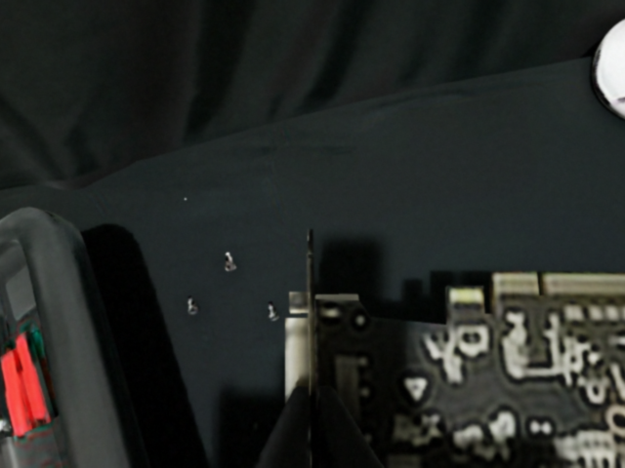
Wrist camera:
(1) How far into the scene is the point at (46, 139), counting from the camera? (Unit: inches)
Solution: Approximately 8.2 inches.
(2) Given 20 inches, is the point at (399, 193) nearer the camera than that?
Solution: Yes.
(3) Can you see whether the point at (114, 13) or the point at (507, 58) is farther from the camera?
Solution: The point at (507, 58).
(4) At what distance from the camera does the point at (479, 454) appear? (Unit: inches)
Solution: Approximately 4.3 inches.
(5) How far from the camera would you say the point at (89, 157) is? (Unit: inches)
Solution: Approximately 9.1 inches.
(6) depth of the point at (478, 28)
(Unit: inches)
Solution: Approximately 9.7 inches.
